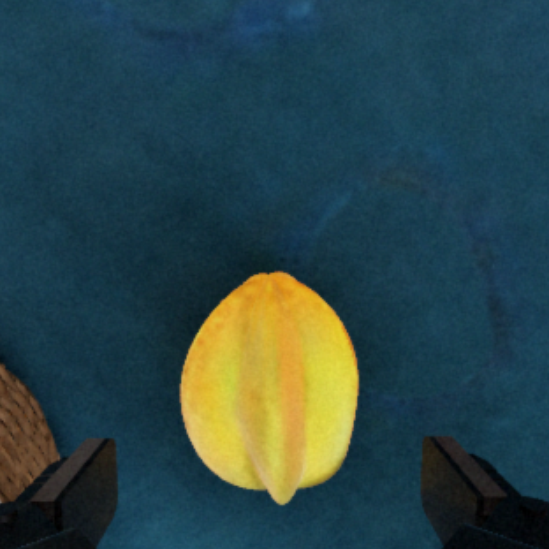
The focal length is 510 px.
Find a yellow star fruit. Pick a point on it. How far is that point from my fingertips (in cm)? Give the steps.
Where the fingertips would meet: at (270, 461), depth ≈ 14.9 cm
Yellow star fruit: at (298, 359), depth ≈ 18.7 cm
Forward = object depth − fingertip depth = 18.7 − 14.9 = 3.8 cm
Right of the fingertips ≈ 0.9 cm
Down from the fingertips ≈ -2.5 cm
Distance = √(forward² + right² + down²) = √(3.8² + 0.9² + (-2.5)²) = 4.6 cm
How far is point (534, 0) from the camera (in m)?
0.19
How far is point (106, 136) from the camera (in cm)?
20.2
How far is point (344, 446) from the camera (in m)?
0.21
